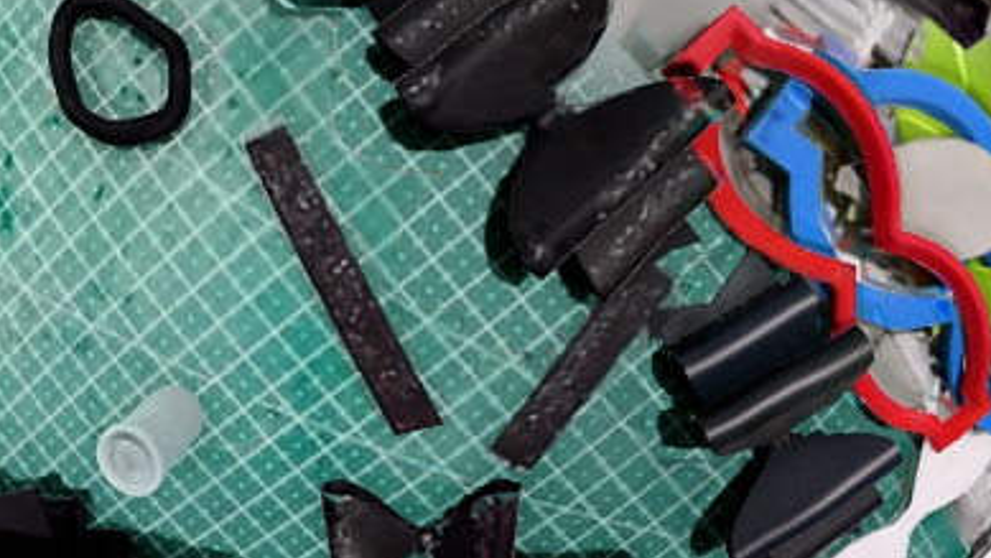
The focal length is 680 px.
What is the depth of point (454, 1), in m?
0.139
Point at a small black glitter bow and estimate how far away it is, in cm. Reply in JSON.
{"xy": [383, 538], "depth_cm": 15.1}
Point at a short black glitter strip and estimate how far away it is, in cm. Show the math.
Location: (615, 322)
Edges: (501, 460), (670, 270)
Size in the image = sqrt((670 - 501)^2 + (460 - 270)^2) = 254 px
Actual size ≈ 6.0 cm
Distance = focal length * actual size / size in the image = 680 * 6.0 / 254 = 16.1 cm
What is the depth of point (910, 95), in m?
0.144
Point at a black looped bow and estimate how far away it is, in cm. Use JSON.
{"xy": [775, 378], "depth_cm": 13.8}
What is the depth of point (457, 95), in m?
0.134
